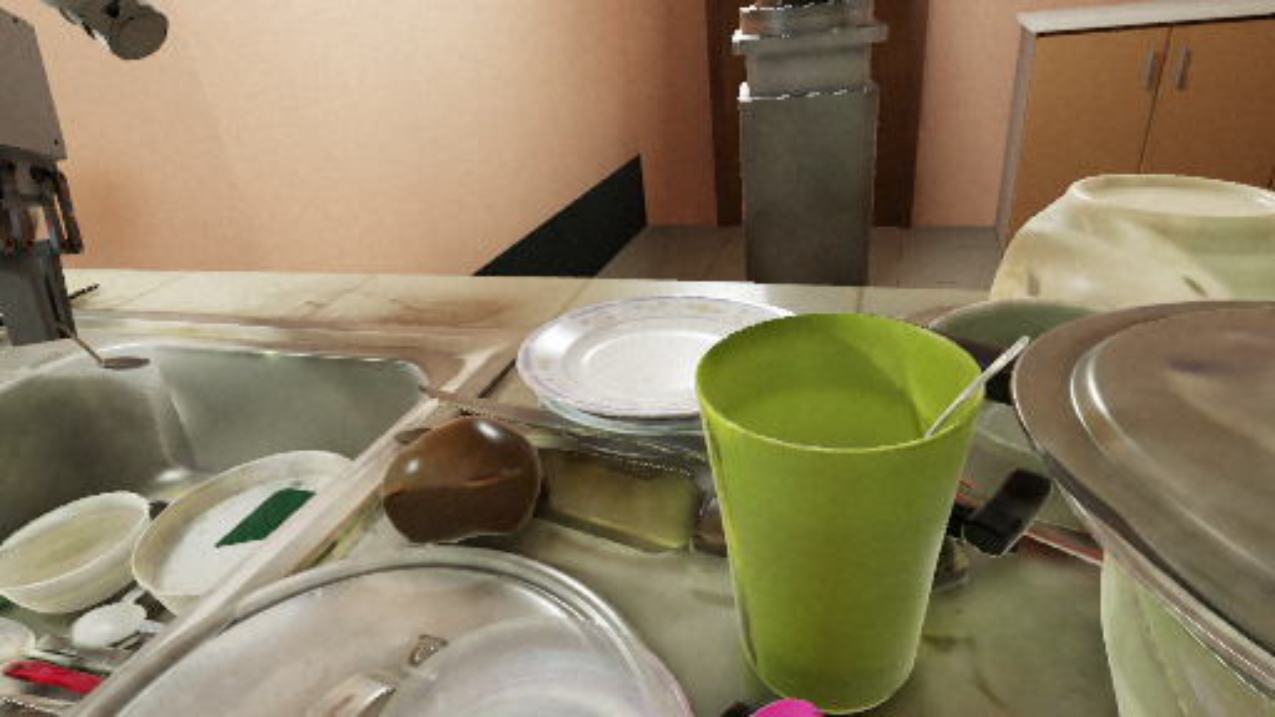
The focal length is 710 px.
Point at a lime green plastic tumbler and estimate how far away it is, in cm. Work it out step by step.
Location: (810, 394)
Endpoints: (761, 677), (858, 313)
Size in pixels = √((858 − 761)² + (677 − 313)²) = 377 px
True size ≈ 14.3 cm
Depth = focal length × true size / size in pixels = 710 × 14.3 / 377 = 26.9 cm
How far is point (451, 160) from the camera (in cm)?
209.8
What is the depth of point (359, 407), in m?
0.623
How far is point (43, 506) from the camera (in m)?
0.650
